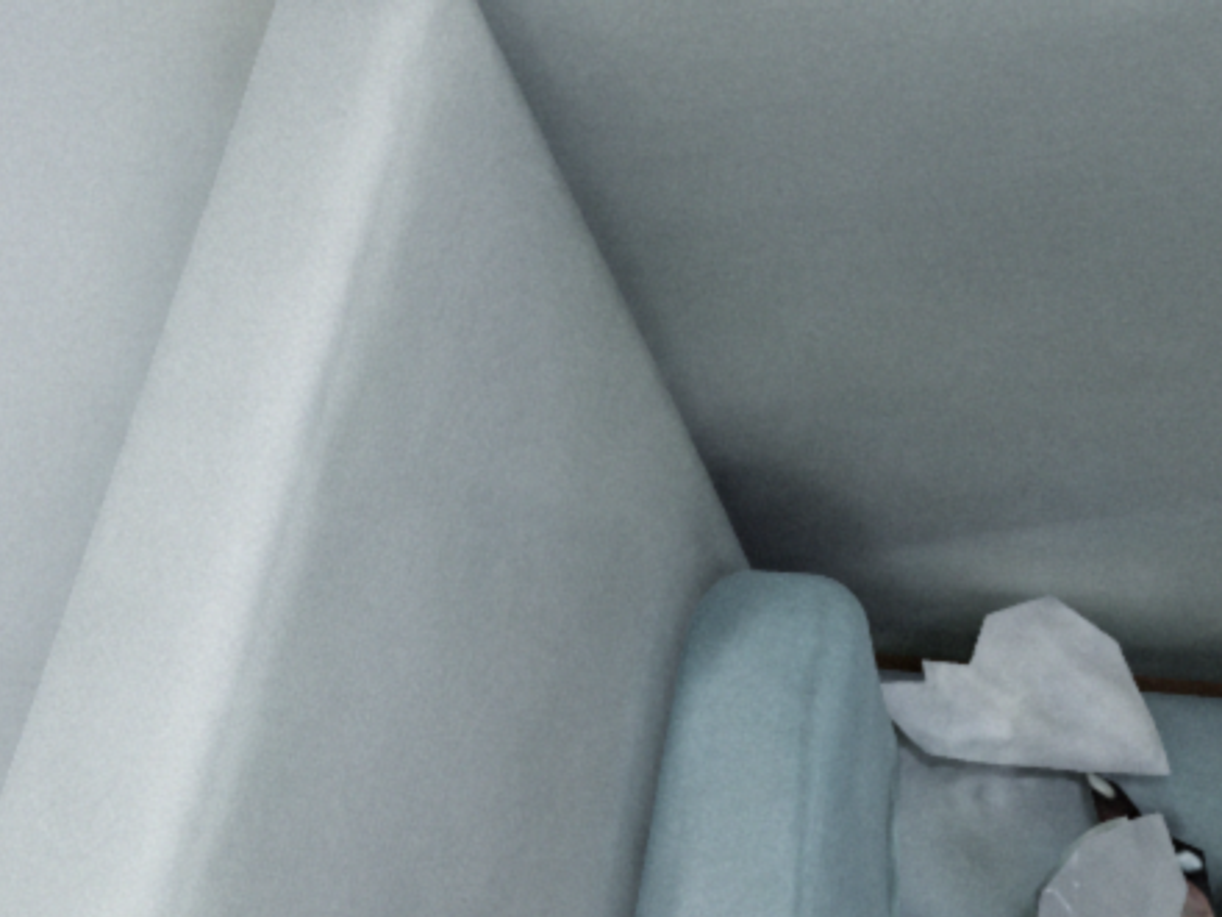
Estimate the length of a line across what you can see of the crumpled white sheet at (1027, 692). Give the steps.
Real span ≈ 11.4 cm
Edge pixels: (1021, 766), (1036, 600)
Span in pixels = √((1036 − 1021)² + (766 − 600)²) = 167 px
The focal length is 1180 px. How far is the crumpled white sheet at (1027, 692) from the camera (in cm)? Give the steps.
Distance = focal length × real span / span in pixels = 1180 × 11.4 / 167 = 80.6 cm
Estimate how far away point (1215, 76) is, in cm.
36.9
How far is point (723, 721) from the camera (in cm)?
59.9
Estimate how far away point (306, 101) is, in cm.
35.6
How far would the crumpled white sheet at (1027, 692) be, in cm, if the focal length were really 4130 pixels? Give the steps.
Distance = focal length × real span / span in pixels = 4130 × 11.4 / 167 = 281.9 cm
